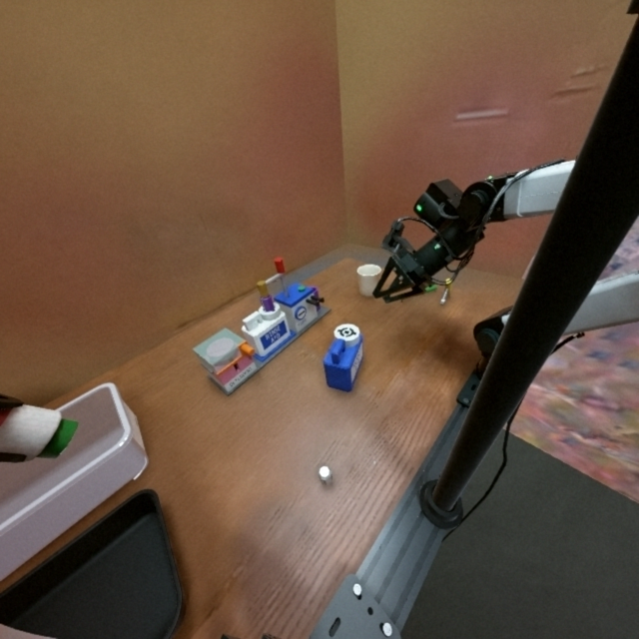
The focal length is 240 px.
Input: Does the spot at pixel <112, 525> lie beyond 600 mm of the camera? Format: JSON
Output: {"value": false}
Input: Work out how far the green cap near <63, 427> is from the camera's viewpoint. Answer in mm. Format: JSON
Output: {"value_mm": 321}
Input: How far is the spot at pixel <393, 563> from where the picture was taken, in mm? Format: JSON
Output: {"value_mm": 296}
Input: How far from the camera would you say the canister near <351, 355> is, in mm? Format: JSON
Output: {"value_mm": 488}
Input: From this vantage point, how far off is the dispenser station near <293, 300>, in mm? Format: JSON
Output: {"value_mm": 640}
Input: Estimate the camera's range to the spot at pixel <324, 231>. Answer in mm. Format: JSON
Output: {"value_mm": 1060}
